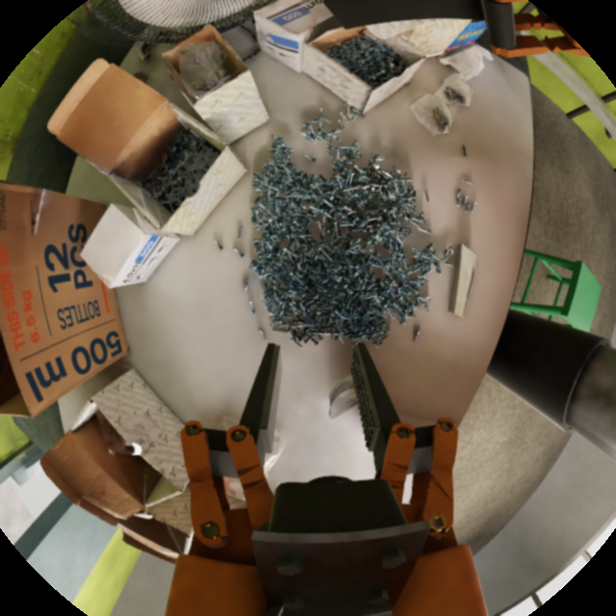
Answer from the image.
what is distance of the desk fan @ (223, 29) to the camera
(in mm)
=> About 229 mm.
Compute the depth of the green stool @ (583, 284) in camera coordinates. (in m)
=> 0.70 m.
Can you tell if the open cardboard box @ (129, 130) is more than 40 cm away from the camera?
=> No
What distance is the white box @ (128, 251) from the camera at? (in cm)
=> Depth: 26 cm.
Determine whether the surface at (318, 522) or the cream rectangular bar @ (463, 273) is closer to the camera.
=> It looks like the surface at (318, 522) is nearer.
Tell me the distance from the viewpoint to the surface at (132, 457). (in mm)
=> 357 mm, roughly.
